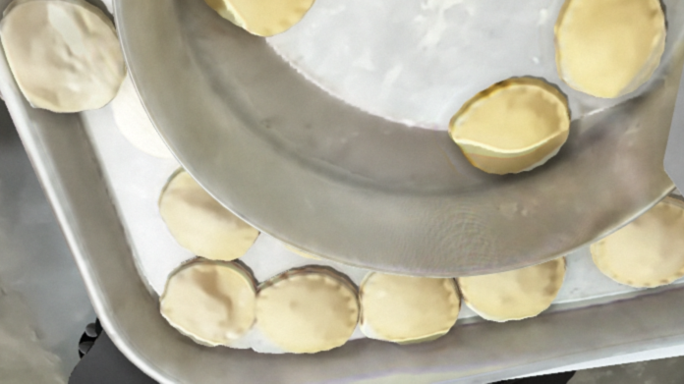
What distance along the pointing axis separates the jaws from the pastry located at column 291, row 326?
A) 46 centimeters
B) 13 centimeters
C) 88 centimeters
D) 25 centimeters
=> D) 25 centimeters
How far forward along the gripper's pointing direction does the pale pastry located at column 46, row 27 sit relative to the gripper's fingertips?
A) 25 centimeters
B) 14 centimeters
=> A) 25 centimeters
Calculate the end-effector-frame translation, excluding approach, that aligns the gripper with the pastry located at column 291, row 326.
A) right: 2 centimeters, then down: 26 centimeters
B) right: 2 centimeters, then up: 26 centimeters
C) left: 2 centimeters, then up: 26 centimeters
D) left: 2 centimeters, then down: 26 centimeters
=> D) left: 2 centimeters, then down: 26 centimeters
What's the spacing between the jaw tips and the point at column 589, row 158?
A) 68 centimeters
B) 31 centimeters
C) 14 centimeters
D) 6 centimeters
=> B) 31 centimeters
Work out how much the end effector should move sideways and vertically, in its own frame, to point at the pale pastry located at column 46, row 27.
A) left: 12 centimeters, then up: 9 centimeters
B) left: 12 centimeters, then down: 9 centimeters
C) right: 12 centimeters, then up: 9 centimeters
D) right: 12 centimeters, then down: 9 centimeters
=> B) left: 12 centimeters, then down: 9 centimeters
